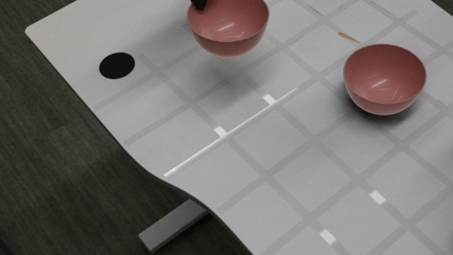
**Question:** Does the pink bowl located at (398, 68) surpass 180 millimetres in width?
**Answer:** Nope.

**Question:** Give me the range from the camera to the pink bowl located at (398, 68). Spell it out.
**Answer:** Nine hundred nineteen millimetres.

